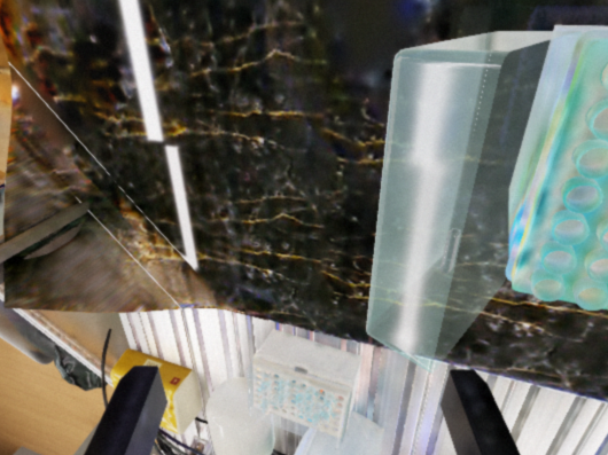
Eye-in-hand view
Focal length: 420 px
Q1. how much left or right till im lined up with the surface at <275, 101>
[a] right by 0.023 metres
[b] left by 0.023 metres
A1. [b] left by 0.023 metres

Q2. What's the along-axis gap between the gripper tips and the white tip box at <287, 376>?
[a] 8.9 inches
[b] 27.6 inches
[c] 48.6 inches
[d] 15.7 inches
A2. [a] 8.9 inches

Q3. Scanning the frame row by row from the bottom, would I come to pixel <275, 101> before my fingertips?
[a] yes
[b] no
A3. [b] no

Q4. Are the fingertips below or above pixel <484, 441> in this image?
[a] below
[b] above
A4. [b] above

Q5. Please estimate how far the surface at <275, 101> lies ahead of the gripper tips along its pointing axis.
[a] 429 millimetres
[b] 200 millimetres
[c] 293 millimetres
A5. [c] 293 millimetres

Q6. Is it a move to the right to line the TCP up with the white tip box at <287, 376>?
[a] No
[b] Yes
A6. [a] No

